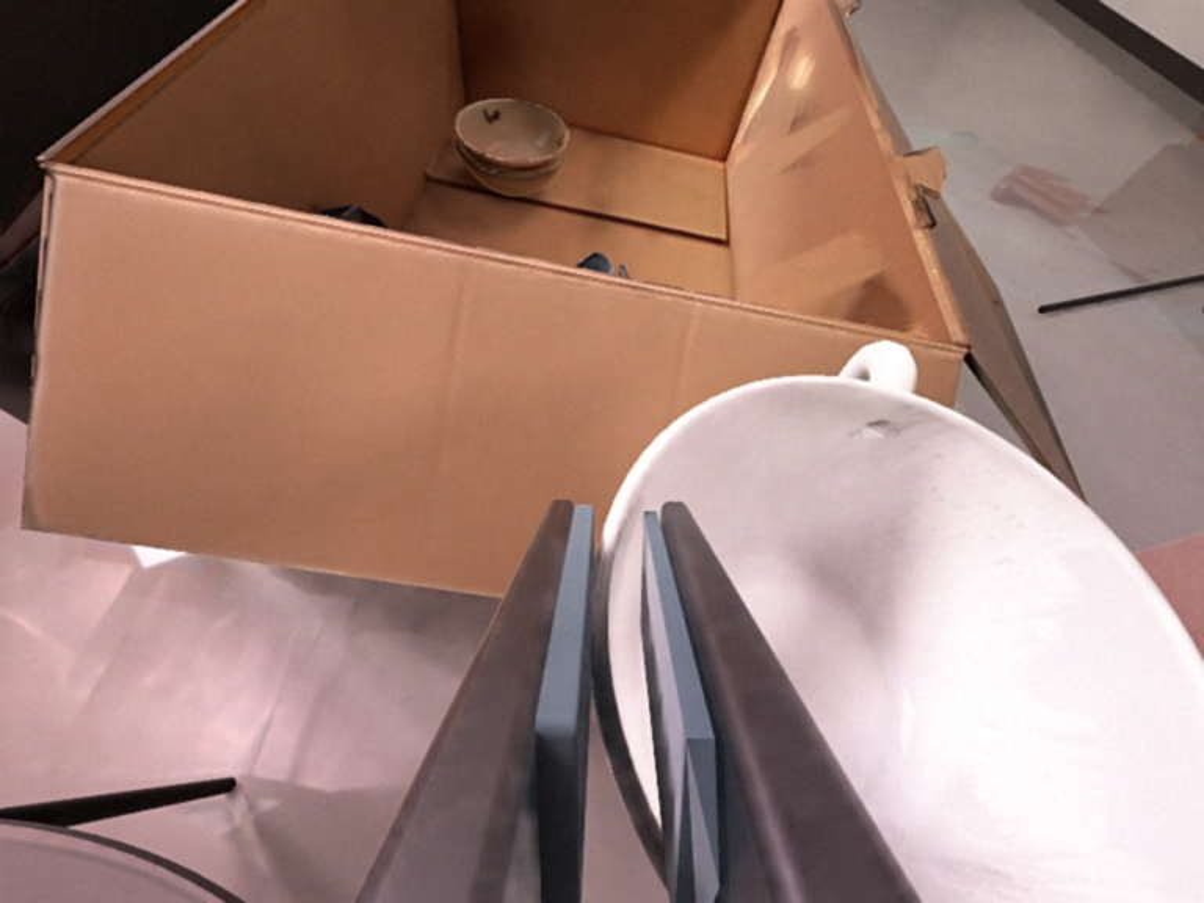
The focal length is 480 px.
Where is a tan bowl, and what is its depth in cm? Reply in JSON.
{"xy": [488, 130], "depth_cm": 59.4}
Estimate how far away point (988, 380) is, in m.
0.235
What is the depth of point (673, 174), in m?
0.686
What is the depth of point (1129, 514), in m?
1.043
